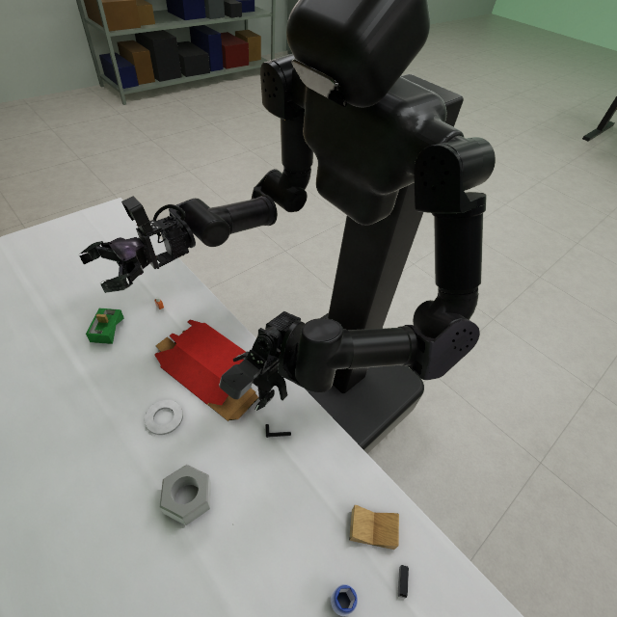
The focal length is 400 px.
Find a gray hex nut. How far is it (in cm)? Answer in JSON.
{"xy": [203, 485], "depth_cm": 76.5}
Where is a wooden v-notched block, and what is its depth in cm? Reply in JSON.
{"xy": [368, 523], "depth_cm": 77.8}
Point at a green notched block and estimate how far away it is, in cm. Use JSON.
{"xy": [98, 325], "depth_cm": 101.1}
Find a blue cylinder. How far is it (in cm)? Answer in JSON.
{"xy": [351, 594], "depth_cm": 68.4}
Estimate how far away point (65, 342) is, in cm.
100.9
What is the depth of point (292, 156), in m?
1.02
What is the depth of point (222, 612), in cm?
68.0
